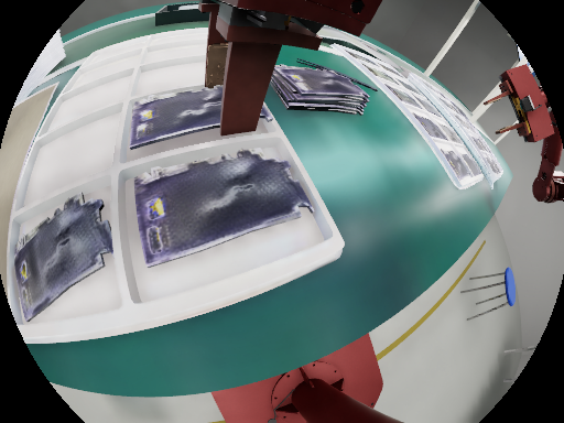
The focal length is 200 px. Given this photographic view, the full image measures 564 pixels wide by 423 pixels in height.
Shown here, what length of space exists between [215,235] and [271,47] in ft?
0.304

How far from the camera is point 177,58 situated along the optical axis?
0.152 meters

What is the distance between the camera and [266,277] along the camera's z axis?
0.084 metres

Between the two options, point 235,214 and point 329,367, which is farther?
point 329,367

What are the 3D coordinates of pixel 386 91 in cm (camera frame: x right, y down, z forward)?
(17.7, -20.3, 26.3)

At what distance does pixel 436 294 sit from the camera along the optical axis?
1009 mm

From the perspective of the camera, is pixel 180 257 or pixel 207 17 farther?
pixel 207 17

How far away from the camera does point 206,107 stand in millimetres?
117

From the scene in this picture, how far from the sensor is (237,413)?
362mm

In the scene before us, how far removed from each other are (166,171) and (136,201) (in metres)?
0.025

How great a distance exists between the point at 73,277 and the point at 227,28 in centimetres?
13.0

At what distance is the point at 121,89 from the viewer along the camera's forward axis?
124 millimetres

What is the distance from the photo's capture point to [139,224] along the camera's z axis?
0.082 metres

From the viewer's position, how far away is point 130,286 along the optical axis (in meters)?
0.066

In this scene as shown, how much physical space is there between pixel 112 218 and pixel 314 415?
53.9 cm

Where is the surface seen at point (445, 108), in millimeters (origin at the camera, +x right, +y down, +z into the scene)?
(454, -286, 366)

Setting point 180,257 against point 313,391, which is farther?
point 313,391

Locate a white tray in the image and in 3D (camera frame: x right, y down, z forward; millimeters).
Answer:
(101, 134), at (-137, -58, 99)
